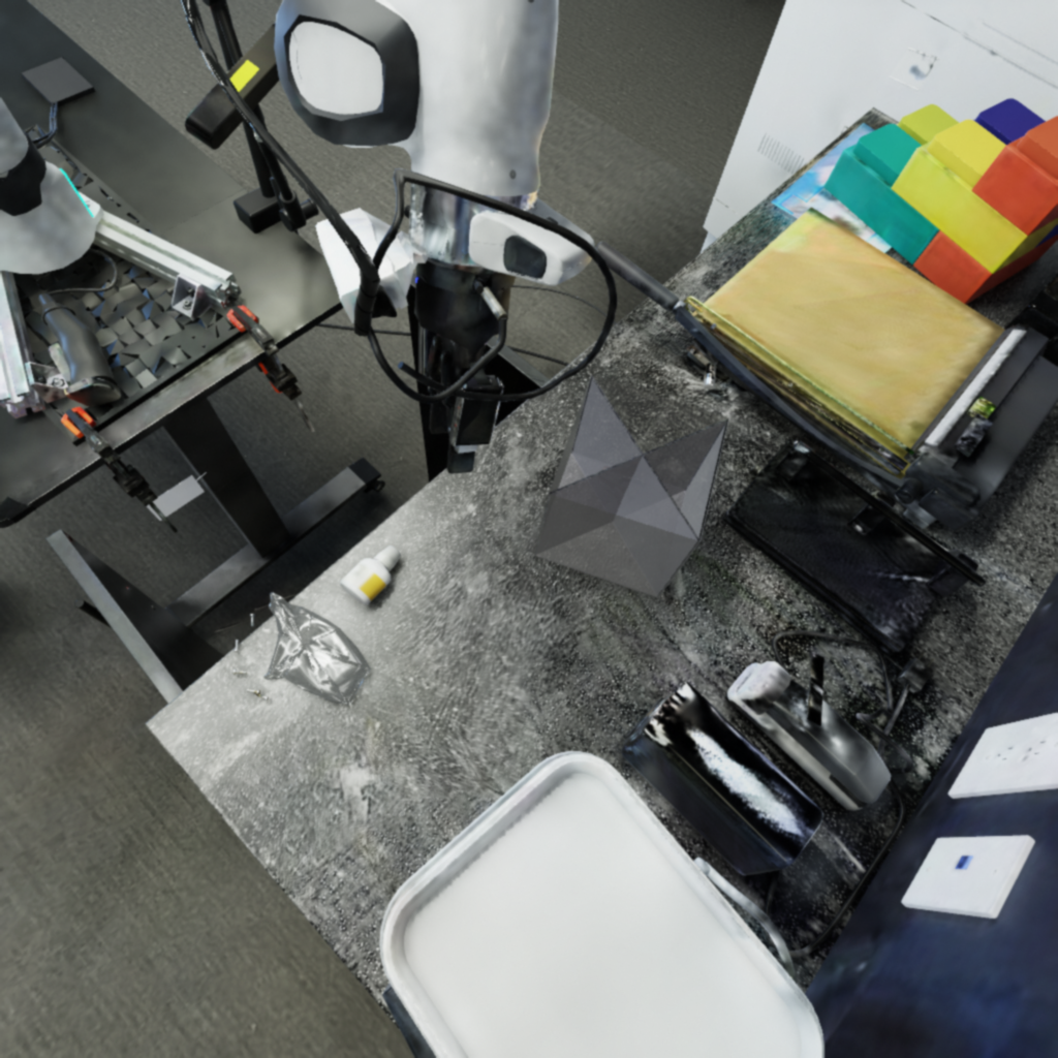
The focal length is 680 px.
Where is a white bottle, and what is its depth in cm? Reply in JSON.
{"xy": [362, 580], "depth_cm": 73.4}
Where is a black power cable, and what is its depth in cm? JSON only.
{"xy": [909, 675], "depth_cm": 74.0}
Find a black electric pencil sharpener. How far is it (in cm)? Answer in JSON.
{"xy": [703, 777], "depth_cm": 60.1}
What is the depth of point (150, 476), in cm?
175.4
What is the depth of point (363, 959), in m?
0.609
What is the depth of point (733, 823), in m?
0.598
